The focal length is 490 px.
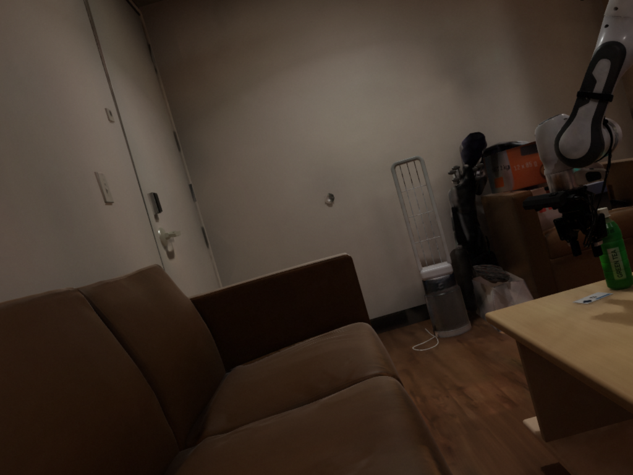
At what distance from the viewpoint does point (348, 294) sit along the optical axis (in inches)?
68.12

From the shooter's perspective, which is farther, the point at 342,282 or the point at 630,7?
the point at 342,282

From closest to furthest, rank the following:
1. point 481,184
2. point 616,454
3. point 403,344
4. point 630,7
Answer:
point 630,7, point 616,454, point 403,344, point 481,184

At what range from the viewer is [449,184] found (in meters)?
3.175

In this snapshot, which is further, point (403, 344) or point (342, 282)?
point (403, 344)

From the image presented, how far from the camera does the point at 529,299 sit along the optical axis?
2561mm

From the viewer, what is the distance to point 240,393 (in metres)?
1.334

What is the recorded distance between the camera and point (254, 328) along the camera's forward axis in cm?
173.1

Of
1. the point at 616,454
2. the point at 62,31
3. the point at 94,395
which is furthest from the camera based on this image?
the point at 62,31

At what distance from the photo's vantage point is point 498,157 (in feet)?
8.925

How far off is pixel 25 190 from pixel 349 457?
41.42 inches

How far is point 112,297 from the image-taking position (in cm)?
123.2

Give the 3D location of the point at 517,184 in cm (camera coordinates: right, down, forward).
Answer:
(107.9, -28.8, 263.7)

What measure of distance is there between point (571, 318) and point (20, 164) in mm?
1433

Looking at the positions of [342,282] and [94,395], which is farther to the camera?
[342,282]

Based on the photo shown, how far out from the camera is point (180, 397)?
124.0 centimetres

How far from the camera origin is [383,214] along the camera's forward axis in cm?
317.9

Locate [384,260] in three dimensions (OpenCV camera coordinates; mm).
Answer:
(444, 151, 3190)

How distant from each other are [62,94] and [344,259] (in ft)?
3.622

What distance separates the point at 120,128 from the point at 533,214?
2022 mm

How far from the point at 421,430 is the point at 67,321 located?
2.351 feet

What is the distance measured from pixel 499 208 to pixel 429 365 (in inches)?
38.70

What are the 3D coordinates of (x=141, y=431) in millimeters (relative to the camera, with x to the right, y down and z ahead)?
(-350, 388, 982)
